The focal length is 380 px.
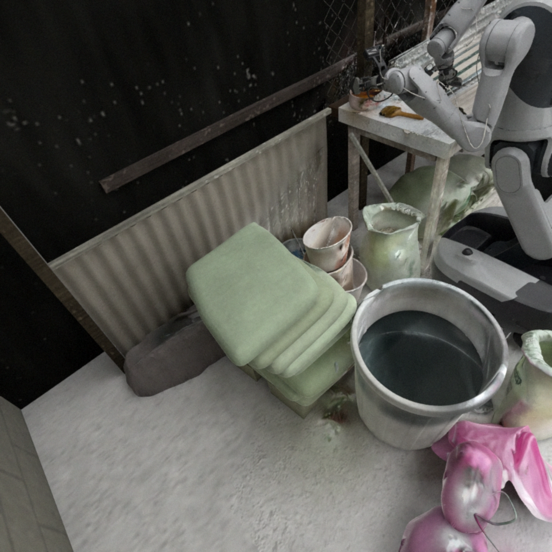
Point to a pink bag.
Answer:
(510, 450)

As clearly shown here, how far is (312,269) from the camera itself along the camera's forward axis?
151.0 centimetres

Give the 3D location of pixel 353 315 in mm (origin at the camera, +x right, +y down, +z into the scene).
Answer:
(297, 149, 1462)

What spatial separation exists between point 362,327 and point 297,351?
0.321 metres

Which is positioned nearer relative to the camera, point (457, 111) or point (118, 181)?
point (457, 111)

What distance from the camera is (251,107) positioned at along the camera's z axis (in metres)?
1.948

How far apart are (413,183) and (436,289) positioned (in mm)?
1090

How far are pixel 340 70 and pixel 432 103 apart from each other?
1.092 m

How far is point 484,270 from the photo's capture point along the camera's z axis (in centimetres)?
174.2

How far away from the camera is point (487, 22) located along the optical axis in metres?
2.409

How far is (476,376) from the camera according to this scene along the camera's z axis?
1356 mm

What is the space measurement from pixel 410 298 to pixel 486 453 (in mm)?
587

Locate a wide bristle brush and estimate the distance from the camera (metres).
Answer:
(391, 110), 1.894 metres

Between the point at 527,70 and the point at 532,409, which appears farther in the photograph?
the point at 532,409

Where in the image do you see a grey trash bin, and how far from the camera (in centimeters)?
[411, 328], 152.4 centimeters

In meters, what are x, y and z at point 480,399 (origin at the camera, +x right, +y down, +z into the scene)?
(0.609, 0.368, 1.146)

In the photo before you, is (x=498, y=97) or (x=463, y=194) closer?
(x=498, y=97)

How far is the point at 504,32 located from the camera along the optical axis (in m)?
1.146

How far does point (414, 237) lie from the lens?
6.212ft

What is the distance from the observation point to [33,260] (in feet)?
4.664
